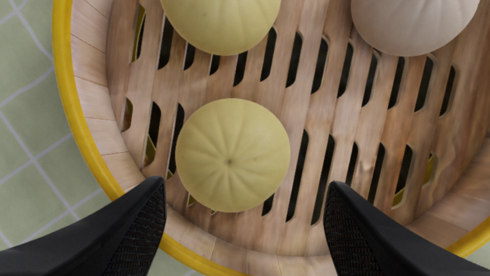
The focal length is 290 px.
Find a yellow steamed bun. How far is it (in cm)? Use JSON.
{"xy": [210, 147], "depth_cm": 12.2}
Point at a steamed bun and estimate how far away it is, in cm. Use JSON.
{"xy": [410, 4], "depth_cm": 11.8}
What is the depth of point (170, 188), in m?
0.158
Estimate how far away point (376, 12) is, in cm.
12.6
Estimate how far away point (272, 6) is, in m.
0.125
